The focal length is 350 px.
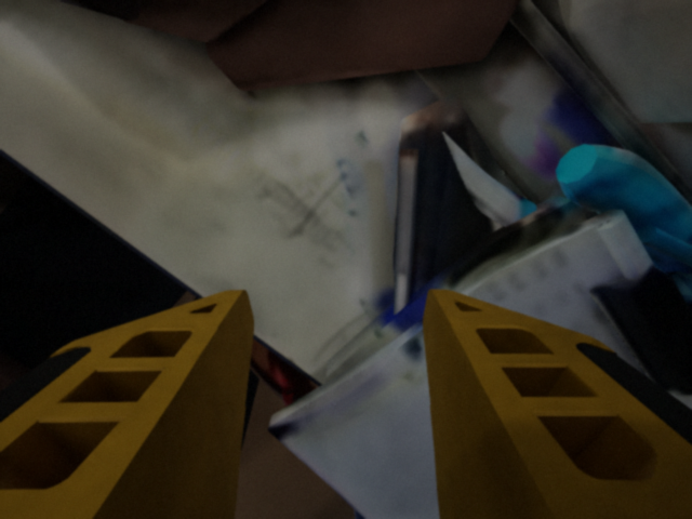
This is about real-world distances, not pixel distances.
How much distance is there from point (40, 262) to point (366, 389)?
40.00 inches

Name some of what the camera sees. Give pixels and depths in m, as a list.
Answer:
- white paper slip (513, 203): 0.129 m
- thin grey rod (406, 189): 0.123 m

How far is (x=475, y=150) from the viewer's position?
12.4 centimetres

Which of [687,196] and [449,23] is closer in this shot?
[449,23]

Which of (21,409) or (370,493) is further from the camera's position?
(370,493)

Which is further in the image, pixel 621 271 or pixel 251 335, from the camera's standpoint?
pixel 621 271

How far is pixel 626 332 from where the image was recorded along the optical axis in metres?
0.121

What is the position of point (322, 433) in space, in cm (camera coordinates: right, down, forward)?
(-0.9, 6.8, 13.7)

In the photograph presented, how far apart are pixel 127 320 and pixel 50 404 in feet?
3.287

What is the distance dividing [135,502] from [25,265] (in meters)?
1.083

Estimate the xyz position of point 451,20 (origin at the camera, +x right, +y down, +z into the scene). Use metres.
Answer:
(0.030, -0.068, 0.100)

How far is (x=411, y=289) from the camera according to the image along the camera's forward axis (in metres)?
0.136

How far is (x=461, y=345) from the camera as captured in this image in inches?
2.43

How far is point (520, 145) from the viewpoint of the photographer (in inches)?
4.95

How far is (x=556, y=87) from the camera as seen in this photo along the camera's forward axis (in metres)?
0.119

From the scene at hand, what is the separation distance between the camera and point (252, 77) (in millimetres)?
111

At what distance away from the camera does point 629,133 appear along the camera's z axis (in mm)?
117
